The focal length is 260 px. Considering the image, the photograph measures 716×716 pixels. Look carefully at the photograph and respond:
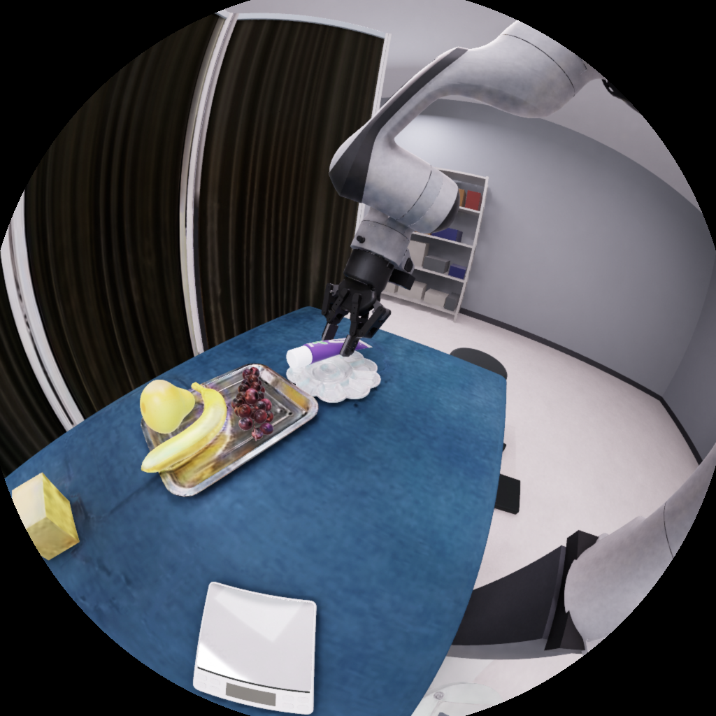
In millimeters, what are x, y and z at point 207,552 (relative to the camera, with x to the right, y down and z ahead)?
(-159, 204, 184)

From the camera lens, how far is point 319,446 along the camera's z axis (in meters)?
0.342

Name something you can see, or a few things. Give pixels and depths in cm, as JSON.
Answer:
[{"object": "white kitchen scale", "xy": [274, 630], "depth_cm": 12.2}, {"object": "yellow pear", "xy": [163, 396], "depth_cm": 27.0}, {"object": "yellow banana", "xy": [195, 437], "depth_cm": 27.5}]

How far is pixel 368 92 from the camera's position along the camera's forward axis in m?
0.483

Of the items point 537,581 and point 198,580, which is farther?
point 537,581

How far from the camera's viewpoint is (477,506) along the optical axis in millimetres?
275

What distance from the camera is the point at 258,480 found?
0.915 feet

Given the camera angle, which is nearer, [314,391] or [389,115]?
[389,115]

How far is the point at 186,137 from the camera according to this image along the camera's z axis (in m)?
0.390

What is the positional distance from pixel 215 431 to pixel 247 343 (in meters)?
0.286

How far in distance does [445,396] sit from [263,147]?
30.91 inches

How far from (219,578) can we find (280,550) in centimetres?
7.5

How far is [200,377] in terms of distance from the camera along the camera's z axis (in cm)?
42.3

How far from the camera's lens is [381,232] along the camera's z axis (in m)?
0.355

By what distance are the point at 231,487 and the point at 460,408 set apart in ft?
1.307

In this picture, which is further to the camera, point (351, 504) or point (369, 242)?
point (369, 242)

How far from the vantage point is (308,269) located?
0.760m

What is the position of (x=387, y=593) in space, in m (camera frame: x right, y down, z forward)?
(0.029, 0.235, 0.179)
